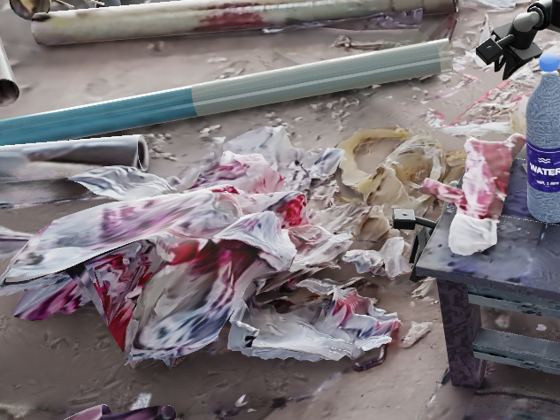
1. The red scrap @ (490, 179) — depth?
roughly 1.60 m
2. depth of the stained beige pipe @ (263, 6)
roughly 2.73 m
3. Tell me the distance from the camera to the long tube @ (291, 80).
roughly 2.44 m
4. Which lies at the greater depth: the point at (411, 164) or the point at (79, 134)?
the point at (79, 134)
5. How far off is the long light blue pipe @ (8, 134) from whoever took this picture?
roughly 2.54 m
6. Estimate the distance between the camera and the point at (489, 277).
roughly 1.46 m
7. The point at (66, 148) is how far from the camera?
roughly 2.38 m
